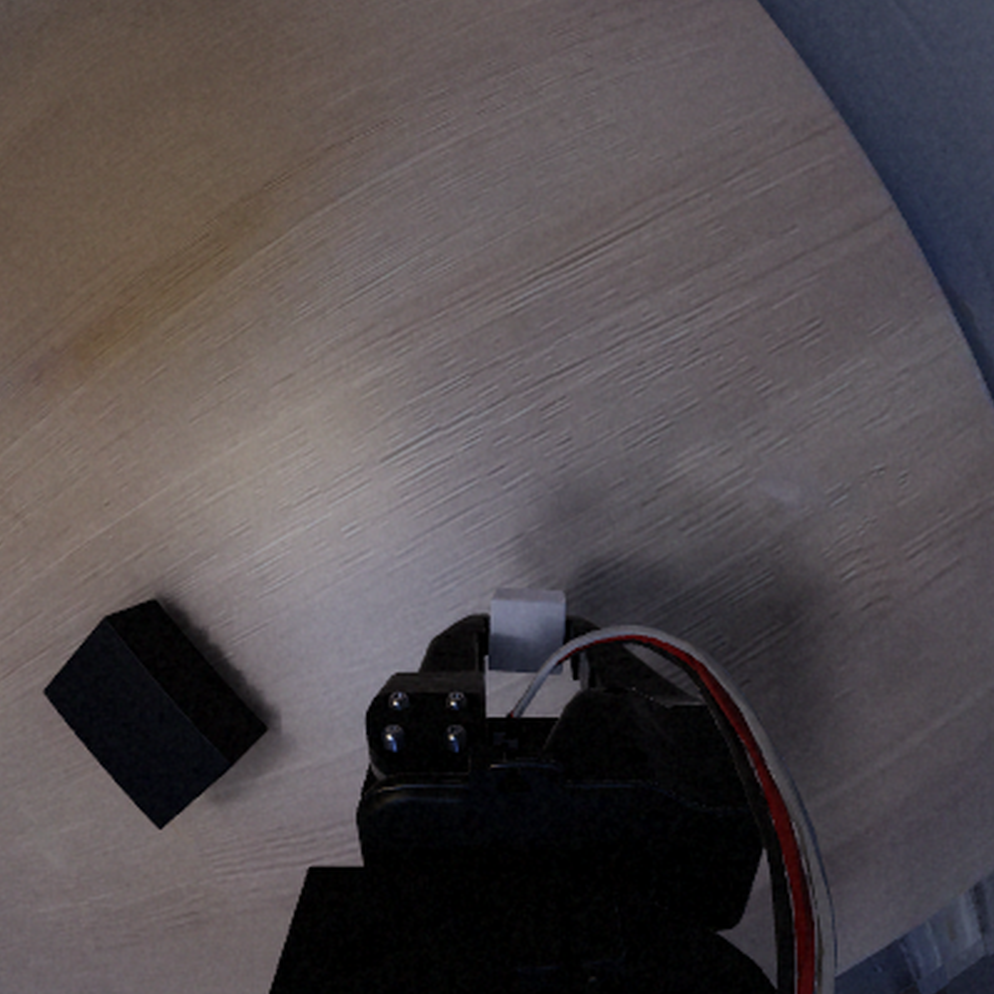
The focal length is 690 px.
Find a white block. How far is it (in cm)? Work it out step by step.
Location: (531, 643)
Edges: (526, 587), (526, 672)
Size in pixels = 672 − 587 = 85 px
True size ≈ 2.3 cm
Distance from the camera = focal length × true size ÷ size in pixels = 690 × 2.3 ÷ 85 = 18.7 cm
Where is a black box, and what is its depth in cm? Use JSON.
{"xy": [180, 723], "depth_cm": 21.1}
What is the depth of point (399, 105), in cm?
25.0
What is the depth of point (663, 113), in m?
0.247
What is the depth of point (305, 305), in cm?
25.0
